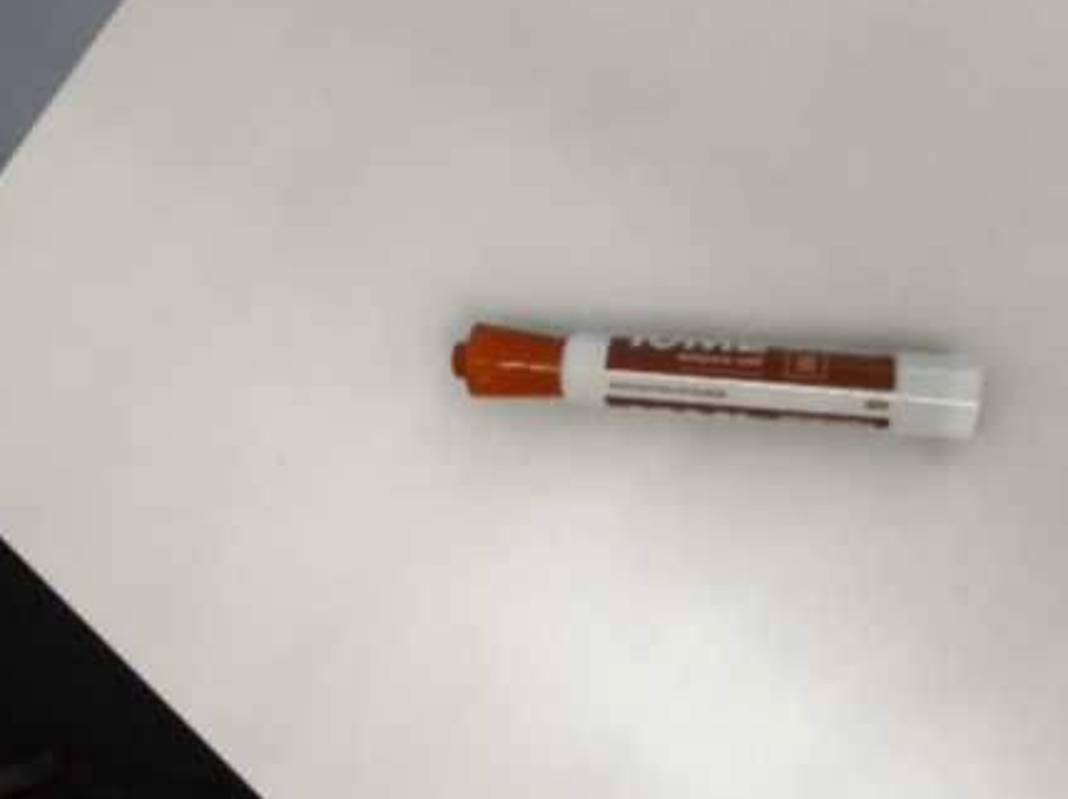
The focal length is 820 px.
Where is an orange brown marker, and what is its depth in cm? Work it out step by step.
Pixel: (636, 379)
Endpoints: (560, 371), (980, 398)
Size in the image = sqrt((980 - 560)**2 + (398 - 371)**2) = 421 px
True size ~ 9.2 cm
Depth = focal length * true size / size in the image = 820 * 9.2 / 421 = 17.9 cm
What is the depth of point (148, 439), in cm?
23.0
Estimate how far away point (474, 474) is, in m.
0.211
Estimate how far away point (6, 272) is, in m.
0.244
